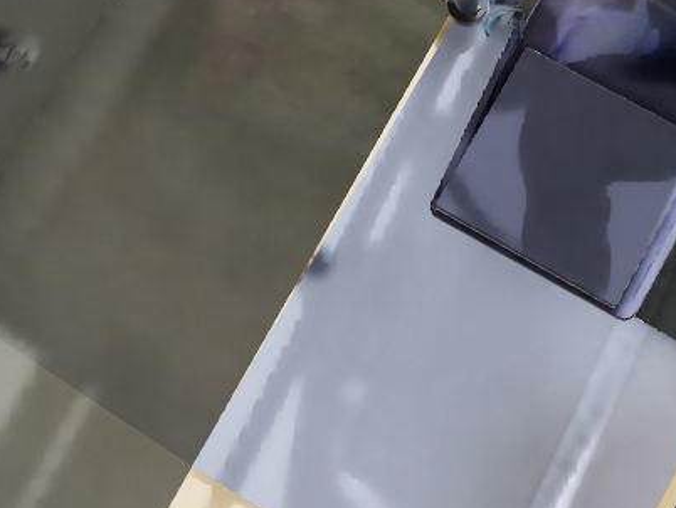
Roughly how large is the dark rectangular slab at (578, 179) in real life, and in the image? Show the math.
True size ≈ 25.9 cm
Opposite edges: (481, 125), (660, 225)
Apparent size = √((660 − 481)² + (225 − 125)²) = 205 px
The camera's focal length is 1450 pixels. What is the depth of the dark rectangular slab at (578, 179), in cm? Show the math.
Depth = focal length × true size ÷ apparent size = 1450 × 25.9 ÷ 205 = 183.2 cm
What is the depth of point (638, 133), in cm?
182.5
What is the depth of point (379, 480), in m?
1.98
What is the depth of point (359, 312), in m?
2.03
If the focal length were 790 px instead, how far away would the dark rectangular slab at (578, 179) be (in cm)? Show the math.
Depth = focal length × true size ÷ apparent size = 790 × 25.9 ÷ 205 = 99.8 cm
